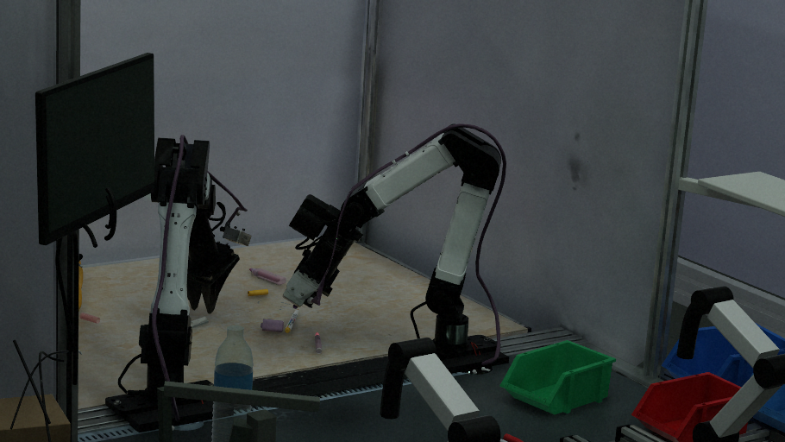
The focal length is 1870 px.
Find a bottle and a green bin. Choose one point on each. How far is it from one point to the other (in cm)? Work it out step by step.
Bottle: at (232, 369), depth: about 292.7 cm
Green bin: at (554, 389), depth: about 334.0 cm
Offset across the image: about 53.1 cm
Depth offset = 334.0 - 292.7 = 41.3 cm
Total distance = sqrt(offset across the image^2 + depth offset^2) = sqrt(53.1^2 + 41.3^2) = 67.3 cm
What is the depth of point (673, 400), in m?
3.349
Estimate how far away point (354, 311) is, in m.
3.812
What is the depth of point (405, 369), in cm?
267.7
